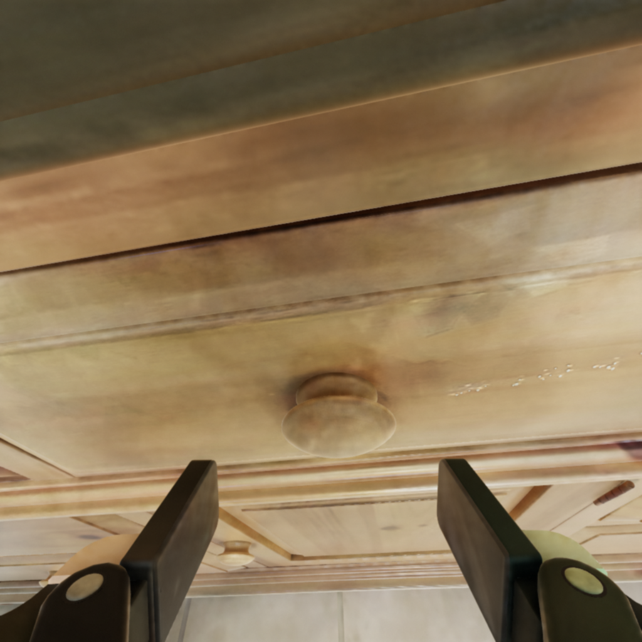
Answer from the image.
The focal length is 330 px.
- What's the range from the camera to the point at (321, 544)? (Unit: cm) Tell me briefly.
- 41.6cm, roughly.
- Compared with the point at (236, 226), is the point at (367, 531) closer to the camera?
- no
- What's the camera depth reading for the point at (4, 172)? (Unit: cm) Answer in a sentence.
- Its depth is about 7.0cm.
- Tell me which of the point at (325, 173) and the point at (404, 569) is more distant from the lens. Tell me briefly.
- The point at (404, 569), by depth.
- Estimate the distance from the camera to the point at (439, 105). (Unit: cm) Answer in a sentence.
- Its depth is about 6.8cm.
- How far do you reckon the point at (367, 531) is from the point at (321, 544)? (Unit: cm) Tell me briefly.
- Just about 9.0cm.
